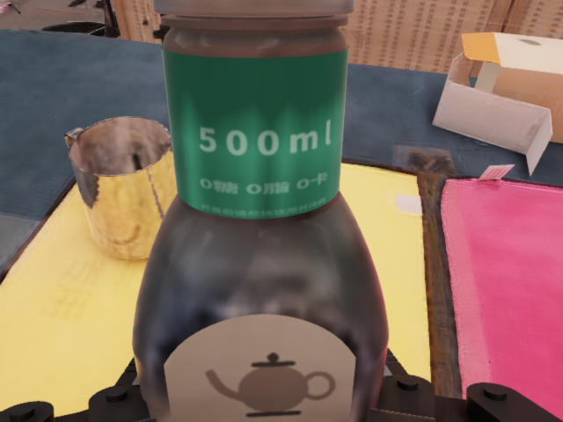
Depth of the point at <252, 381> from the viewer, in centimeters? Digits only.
9.4

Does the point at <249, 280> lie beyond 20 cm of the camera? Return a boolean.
False

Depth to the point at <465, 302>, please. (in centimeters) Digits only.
29.9

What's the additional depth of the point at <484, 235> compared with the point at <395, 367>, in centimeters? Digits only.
21.5

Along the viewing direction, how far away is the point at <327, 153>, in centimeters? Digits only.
9.0

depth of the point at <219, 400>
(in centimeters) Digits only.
9.6

